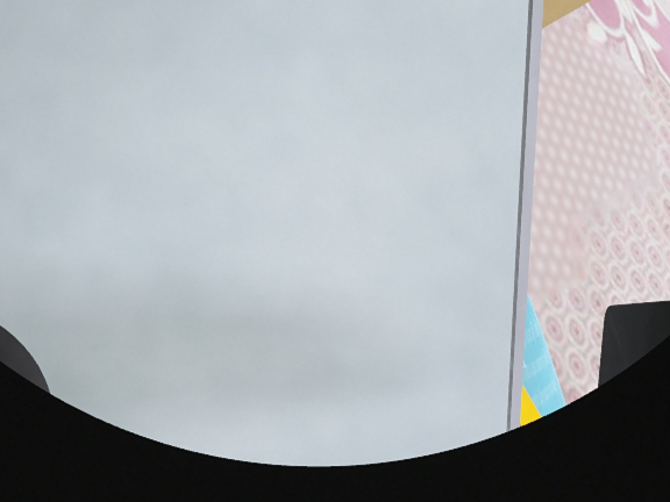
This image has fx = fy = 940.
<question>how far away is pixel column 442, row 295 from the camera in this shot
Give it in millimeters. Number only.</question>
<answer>136</answer>
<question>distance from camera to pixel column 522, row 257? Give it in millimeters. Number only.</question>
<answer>134</answer>
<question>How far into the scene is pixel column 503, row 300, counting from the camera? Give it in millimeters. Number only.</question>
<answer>135</answer>
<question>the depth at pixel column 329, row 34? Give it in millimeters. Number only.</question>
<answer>131</answer>
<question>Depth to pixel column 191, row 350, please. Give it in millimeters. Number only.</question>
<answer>141</answer>
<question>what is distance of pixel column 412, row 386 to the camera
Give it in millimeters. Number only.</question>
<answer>138</answer>
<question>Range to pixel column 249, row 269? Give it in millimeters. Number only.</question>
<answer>138</answer>
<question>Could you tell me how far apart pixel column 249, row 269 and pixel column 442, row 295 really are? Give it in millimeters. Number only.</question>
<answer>28</answer>
